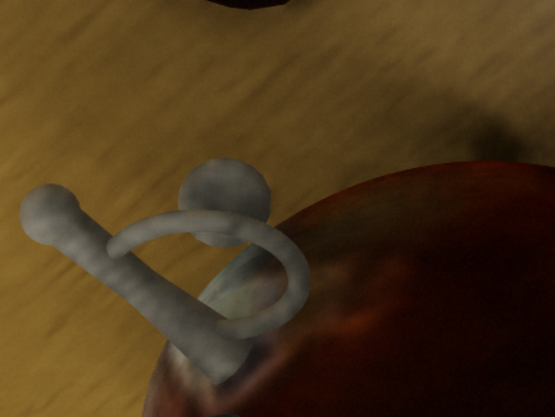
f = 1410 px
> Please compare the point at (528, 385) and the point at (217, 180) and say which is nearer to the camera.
the point at (528, 385)
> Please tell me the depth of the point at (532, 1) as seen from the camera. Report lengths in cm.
~20.3 cm
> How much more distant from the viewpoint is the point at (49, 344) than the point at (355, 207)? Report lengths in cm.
~6.8 cm
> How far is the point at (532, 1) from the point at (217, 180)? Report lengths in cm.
~7.6 cm
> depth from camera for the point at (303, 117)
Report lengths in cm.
~20.7 cm
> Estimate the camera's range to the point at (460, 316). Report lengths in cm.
~12.7 cm
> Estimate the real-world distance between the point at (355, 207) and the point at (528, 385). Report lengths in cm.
~3.2 cm
